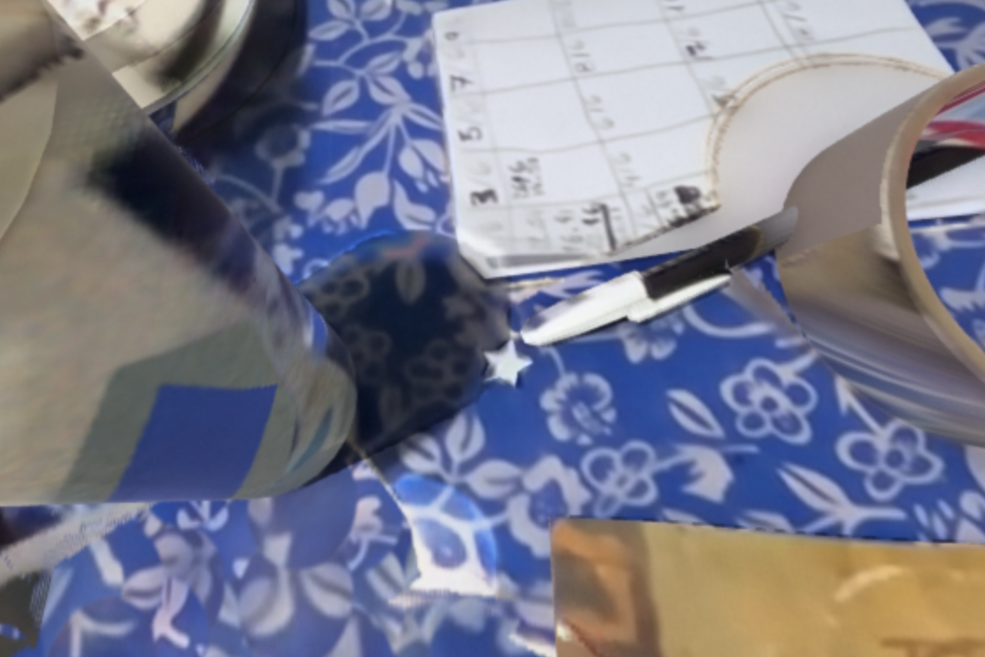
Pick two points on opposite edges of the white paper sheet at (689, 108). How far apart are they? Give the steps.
True size ≈ 15.8 cm
Edges: (447, 149), (949, 65)
Size in the image = √((949 − 447)² + (149 − 65)²) = 509 px
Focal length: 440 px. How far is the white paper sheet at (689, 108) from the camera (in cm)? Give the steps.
Depth = focal length × true size / size in the image = 440 × 15.8 / 509 = 13.7 cm
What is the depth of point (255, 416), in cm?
7.6
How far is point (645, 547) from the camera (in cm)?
10.8
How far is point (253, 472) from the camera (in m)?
0.09
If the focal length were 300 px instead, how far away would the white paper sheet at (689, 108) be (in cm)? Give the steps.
Depth = focal length × true size / size in the image = 300 × 15.8 / 509 = 9.3 cm
